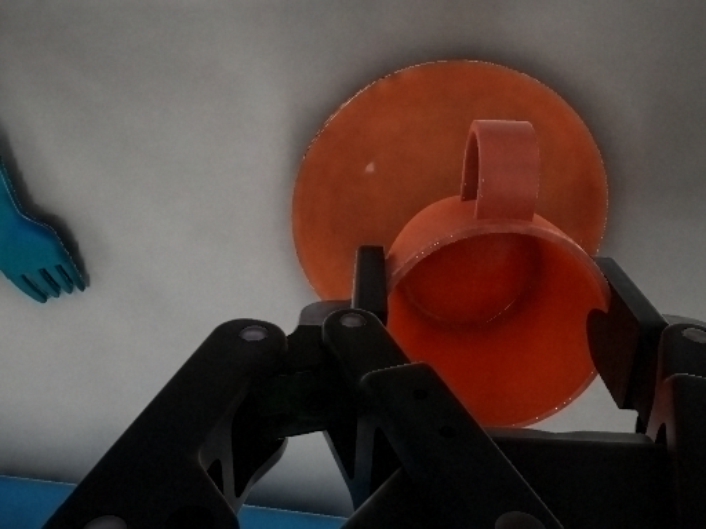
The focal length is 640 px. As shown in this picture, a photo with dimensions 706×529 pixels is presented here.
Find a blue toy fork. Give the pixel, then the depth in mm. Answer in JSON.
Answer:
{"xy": [18, 243], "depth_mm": 210}

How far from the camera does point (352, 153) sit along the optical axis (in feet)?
0.654

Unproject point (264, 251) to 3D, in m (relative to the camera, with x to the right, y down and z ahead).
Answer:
(-0.031, -0.005, 0.220)

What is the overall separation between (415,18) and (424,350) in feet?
0.317

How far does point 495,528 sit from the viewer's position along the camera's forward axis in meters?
0.072

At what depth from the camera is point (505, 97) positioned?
18.9cm

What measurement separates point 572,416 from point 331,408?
15.8 centimetres

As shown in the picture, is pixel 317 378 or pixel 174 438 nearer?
pixel 174 438

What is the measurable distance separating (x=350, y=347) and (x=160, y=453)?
0.125 ft

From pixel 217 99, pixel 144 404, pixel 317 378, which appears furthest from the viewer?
pixel 144 404

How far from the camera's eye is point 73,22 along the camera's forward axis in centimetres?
18.8

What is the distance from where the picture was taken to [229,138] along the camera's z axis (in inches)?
7.97

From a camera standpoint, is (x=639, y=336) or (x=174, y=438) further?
(x=639, y=336)

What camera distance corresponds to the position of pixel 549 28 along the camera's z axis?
0.186 metres

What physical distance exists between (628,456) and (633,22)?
14.1cm

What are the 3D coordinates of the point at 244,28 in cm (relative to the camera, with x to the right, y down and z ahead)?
(-3.2, -7.0, 18.8)

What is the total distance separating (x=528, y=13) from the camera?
0.185m

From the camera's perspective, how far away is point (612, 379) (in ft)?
0.471
